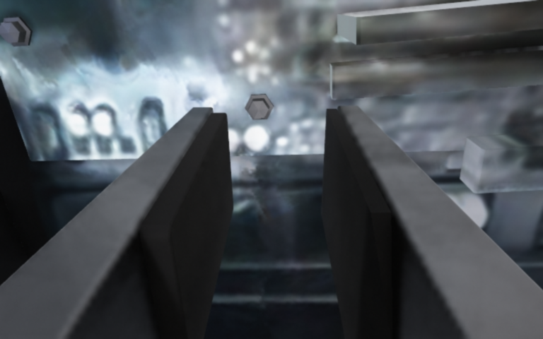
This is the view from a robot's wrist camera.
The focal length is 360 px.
Query: What's the distance from my viewpoint to the hexagonal screw seen at (261, 111)?
Result: Estimated at 9.1 cm.
Query: I'd like the distance from the camera to pixel (79, 6).
Result: About 8.5 cm from the camera.
Query: Which is farther out, pixel (495, 228) or pixel (493, 128)?
Result: Pixel (495, 228), I'd say.
Query: i need the depth for pixel (100, 117)
Result: It's roughly 9.7 cm from the lens.
Query: pixel (509, 164) further than 7 cm from cam
Result: Yes
Query: Which of pixel (16, 75) and pixel (530, 234) is at the greater distance from the camera?
Result: Pixel (530, 234) is deeper.
